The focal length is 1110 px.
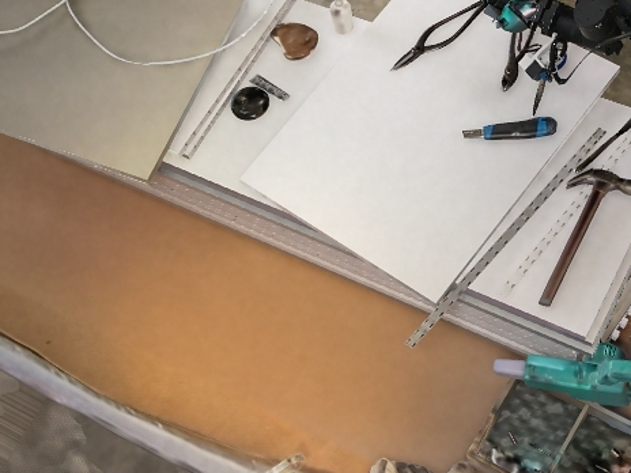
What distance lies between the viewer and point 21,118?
7.838ft

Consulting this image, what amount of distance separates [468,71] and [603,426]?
77.2cm

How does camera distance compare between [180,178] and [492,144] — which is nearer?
[492,144]

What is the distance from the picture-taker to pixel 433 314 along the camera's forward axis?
2111mm

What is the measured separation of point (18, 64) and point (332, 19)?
0.70 meters

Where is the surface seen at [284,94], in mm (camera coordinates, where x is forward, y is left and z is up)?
(2382, 66, 305)

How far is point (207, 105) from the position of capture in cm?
238.0

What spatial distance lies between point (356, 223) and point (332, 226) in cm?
4.9

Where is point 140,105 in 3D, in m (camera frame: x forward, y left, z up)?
(2.357, 0.372, 0.279)

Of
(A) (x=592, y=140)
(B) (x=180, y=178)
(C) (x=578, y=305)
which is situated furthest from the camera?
(B) (x=180, y=178)

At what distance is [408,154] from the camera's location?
2266mm

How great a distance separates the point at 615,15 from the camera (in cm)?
196.1

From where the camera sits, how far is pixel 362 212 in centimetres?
221.9

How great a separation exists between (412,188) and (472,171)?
0.12 meters

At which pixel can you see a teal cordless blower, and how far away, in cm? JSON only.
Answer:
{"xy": [614, 373], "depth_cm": 200.2}

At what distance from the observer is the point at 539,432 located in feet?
7.11

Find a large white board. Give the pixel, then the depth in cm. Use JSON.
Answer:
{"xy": [367, 132], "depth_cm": 230.5}

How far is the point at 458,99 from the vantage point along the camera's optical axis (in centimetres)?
230.8

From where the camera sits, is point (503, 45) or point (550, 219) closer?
point (550, 219)
